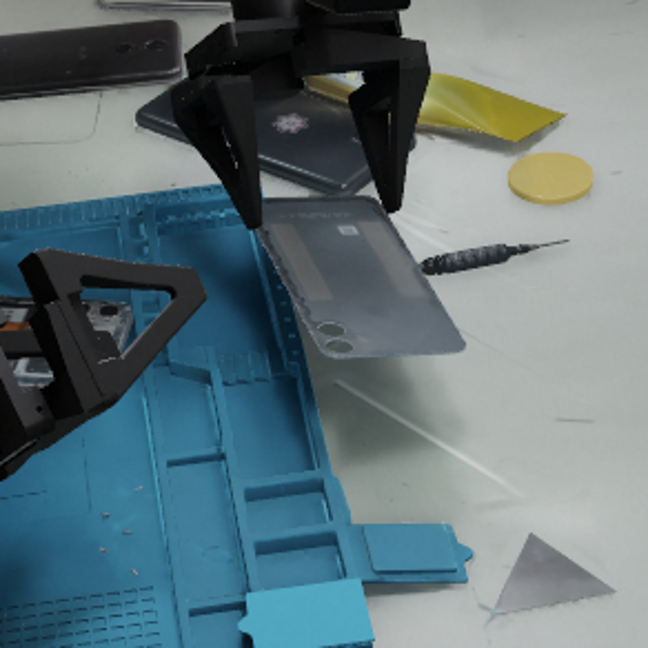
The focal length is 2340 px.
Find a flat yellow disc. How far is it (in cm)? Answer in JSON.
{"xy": [562, 185], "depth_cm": 135.3}
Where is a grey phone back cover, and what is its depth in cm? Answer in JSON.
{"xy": [362, 274], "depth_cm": 118.9}
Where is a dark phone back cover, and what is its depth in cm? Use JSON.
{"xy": [78, 67], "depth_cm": 147.7}
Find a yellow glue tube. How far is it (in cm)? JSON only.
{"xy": [451, 92], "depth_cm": 140.9}
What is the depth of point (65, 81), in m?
1.466
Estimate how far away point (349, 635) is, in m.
1.058
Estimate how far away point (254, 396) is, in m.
1.219
